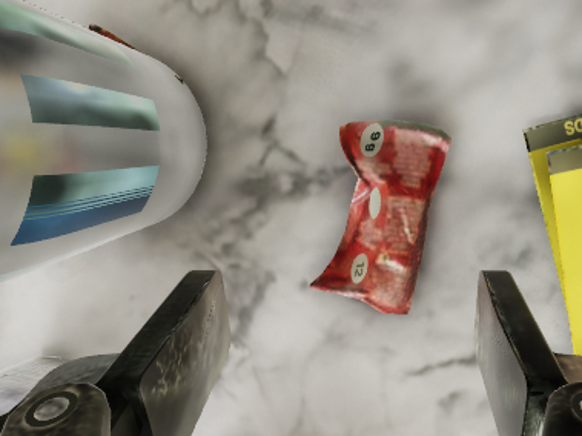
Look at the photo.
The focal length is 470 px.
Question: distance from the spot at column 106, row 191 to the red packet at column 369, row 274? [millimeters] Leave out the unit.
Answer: 81

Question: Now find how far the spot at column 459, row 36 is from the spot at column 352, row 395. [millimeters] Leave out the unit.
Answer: 136

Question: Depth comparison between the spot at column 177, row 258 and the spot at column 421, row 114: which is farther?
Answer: spot at column 177, row 258

